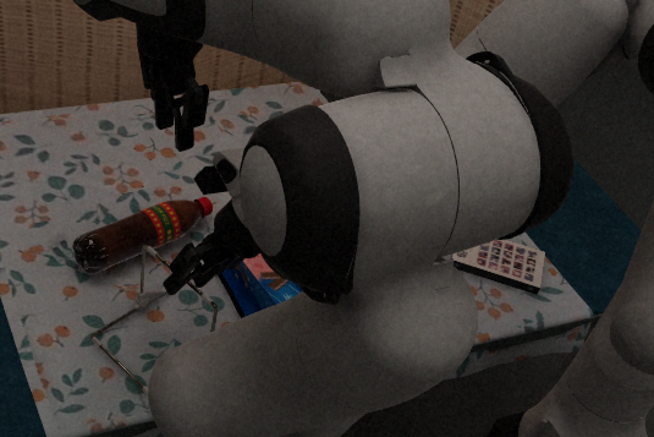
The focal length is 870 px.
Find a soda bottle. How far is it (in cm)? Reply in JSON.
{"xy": [91, 249], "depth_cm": 130.6}
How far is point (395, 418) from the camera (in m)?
2.131
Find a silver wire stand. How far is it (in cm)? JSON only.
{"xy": [142, 296], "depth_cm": 129.1}
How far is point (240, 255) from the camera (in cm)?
108.6
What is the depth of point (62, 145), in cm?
155.5
